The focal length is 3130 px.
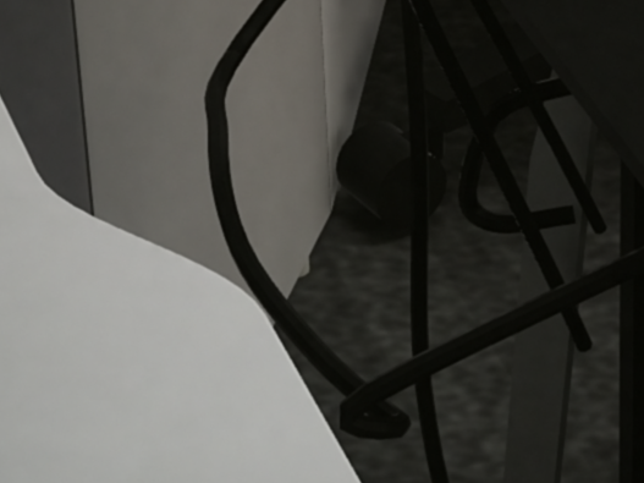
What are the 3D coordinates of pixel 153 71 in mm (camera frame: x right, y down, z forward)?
(-82, -83, 1533)

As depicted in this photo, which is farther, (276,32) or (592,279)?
(276,32)

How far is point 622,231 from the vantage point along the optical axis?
829mm

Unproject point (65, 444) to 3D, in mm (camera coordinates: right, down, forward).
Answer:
(-39, 31, 483)

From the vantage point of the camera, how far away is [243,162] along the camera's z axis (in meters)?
1.707

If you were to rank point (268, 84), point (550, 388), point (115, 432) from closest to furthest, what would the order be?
point (115, 432), point (550, 388), point (268, 84)

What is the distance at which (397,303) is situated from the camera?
1839 mm

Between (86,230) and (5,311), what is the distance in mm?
28

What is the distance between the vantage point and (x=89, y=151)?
4.754 feet

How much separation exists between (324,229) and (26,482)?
1444 mm

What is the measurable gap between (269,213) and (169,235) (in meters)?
0.192

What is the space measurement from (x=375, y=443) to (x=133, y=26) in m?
0.328

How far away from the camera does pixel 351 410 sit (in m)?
0.655

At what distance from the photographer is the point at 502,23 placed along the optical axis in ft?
7.035

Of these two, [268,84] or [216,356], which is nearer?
[216,356]

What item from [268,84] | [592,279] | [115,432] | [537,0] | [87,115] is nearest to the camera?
[115,432]

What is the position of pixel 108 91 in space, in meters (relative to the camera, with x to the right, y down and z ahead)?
(-0.100, -0.070, 1.467)

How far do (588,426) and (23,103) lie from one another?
0.441m

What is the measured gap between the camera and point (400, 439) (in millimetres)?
1718

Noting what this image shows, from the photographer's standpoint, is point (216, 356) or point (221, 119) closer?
point (216, 356)

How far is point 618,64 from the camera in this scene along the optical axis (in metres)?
0.679

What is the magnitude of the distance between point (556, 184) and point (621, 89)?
21.2 centimetres

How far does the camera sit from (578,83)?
67.3 centimetres
